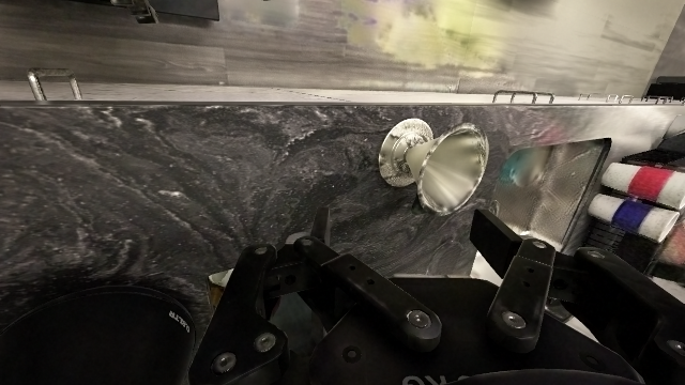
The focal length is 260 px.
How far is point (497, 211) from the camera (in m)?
0.834
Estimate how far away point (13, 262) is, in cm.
20.6
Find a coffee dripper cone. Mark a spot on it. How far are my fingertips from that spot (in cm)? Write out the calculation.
Where the fingertips would meet: at (397, 212), depth ≈ 17.1 cm
Coffee dripper cone: at (456, 165), depth ≈ 33.2 cm
Ahead = object depth - fingertip depth = 33.2 - 17.1 = 16.1 cm
Right of the fingertips ≈ 10.9 cm
Down from the fingertips ≈ -4.8 cm
Distance = sqrt(ahead^2 + right^2 + down^2) = sqrt(16.1^2 + 10.9^2 + (-4.8)^2) = 20.0 cm
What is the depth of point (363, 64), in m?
1.199
